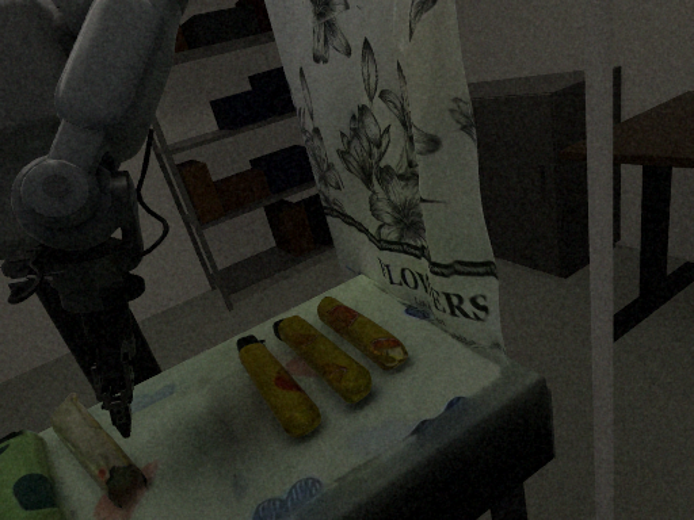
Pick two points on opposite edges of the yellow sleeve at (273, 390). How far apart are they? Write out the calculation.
Real span ≈ 4.9 cm
Endpoints: (263, 399), (292, 377)
Span in pixels = √((292 - 263)² + (399 - 377)²) = 36 px
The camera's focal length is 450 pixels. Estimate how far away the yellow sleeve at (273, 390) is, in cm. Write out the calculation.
Distance from the camera = focal length × real span / span in pixels = 450 × 4.9 / 36 = 61.2 cm
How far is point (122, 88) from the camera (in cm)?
43.6
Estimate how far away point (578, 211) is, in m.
1.977
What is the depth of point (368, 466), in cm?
51.3
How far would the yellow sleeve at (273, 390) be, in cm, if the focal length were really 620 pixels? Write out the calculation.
Distance from the camera = focal length × real span / span in pixels = 620 × 4.9 / 36 = 84.4 cm
